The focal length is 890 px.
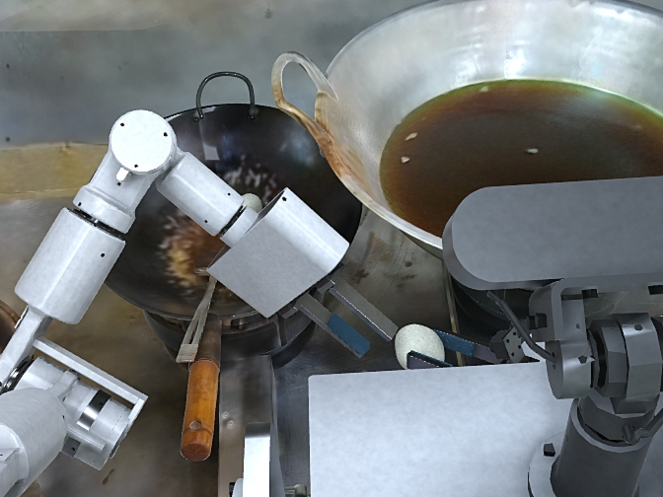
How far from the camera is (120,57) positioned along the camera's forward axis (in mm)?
1622

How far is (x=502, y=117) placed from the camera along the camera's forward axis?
133.6cm

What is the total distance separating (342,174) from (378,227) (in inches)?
17.57

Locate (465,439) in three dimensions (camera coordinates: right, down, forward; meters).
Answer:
(0.076, 0.108, 0.507)

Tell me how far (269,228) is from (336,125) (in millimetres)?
344

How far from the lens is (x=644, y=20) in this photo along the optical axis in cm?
133.7

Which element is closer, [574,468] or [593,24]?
[574,468]

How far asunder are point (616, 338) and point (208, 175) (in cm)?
59.9

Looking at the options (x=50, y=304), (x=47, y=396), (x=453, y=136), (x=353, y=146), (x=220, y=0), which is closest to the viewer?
(x=47, y=396)

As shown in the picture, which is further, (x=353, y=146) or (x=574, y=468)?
(x=353, y=146)

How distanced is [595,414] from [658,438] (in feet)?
0.359

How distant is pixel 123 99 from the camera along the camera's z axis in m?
1.686

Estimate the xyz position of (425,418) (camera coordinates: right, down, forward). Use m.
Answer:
(0.055, 0.099, 0.518)

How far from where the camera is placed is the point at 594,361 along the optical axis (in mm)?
387

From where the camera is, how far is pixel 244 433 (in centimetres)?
115.6

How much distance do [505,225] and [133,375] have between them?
1020 mm

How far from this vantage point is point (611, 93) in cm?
136.9

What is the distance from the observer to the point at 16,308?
1.430 m

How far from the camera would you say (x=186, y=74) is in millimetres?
1651

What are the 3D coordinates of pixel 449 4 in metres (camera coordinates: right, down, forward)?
(0.181, -0.376, 1.368)

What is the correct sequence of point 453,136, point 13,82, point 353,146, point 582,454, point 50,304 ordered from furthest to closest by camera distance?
point 13,82, point 453,136, point 353,146, point 50,304, point 582,454

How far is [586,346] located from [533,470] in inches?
4.86

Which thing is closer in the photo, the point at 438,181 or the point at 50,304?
the point at 50,304
